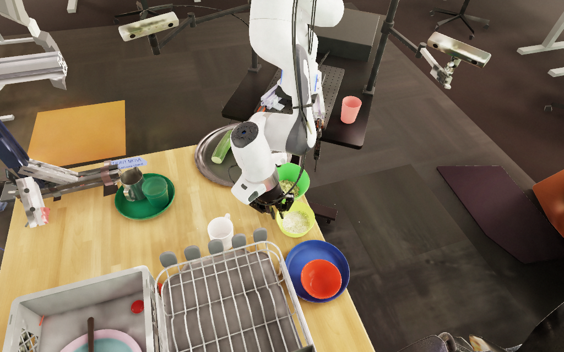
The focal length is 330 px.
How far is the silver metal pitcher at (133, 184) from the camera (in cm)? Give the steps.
Physical size ~ 10.3 cm
Opposite edges: (129, 169), (138, 200)
Apparent size = sqrt((138 - 129)**2 + (200 - 169)**2) = 32 px
Distance from the camera = focal length * physical size / apparent size = 330 * 10.3 / 32 = 106.2 cm
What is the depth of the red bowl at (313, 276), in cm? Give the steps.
Physical size ~ 10.9 cm
Opposite edges: (300, 278), (341, 278)
Apparent size = 341 - 300 = 41 px
Distance from the camera = focal length * physical size / apparent size = 330 * 10.9 / 41 = 87.7 cm
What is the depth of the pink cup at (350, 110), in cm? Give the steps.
Physical size ~ 11.0 cm
Opposite edges: (349, 123), (352, 96)
Apparent size = sqrt((352 - 349)**2 + (123 - 96)**2) = 27 px
Distance from the camera = focal length * physical size / apparent size = 330 * 11.0 / 27 = 134.4 cm
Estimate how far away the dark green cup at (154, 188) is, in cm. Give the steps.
Physical size ~ 10.0 cm
Opposite edges: (153, 176), (156, 207)
Apparent size = sqrt((156 - 153)**2 + (207 - 176)**2) = 31 px
Distance from the camera = focal length * physical size / apparent size = 330 * 10.0 / 31 = 106.5 cm
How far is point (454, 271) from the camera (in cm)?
179.5
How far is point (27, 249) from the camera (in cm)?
96.2
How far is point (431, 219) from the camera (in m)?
2.007
